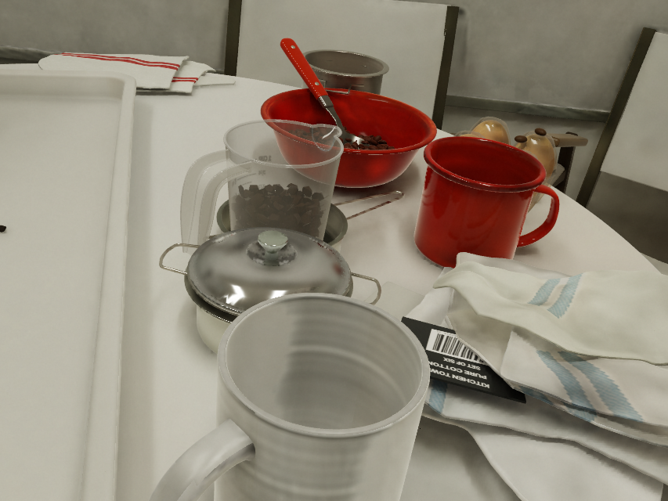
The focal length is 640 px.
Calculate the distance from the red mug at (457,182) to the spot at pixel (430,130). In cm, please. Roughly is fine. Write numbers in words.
Sixteen centimetres.
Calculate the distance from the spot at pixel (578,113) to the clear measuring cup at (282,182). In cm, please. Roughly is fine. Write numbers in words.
One hundred eighteen centimetres.
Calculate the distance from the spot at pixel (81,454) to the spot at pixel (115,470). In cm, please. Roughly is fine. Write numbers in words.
Four centimetres.
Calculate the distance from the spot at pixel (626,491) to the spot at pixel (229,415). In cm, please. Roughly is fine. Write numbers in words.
Nineteen centimetres.
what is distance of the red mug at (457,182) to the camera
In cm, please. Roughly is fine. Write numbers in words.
Forty-five centimetres.
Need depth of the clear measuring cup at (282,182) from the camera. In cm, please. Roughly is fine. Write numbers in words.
Forty-two centimetres.
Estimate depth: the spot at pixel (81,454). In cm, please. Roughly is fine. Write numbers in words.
Thirty centimetres.
